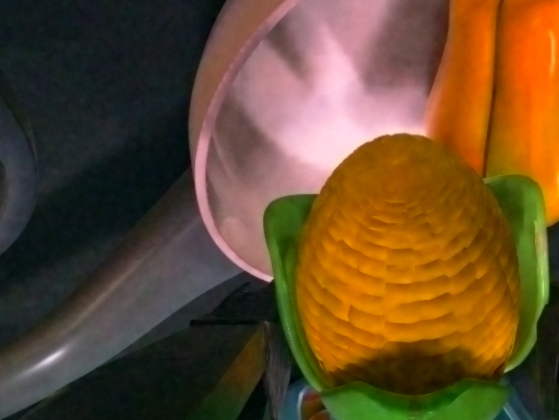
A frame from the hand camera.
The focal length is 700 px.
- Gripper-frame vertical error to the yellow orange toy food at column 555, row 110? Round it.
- Up: 4 centimeters.
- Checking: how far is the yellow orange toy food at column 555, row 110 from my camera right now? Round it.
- 15 centimeters.
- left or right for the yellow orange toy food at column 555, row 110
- Right.
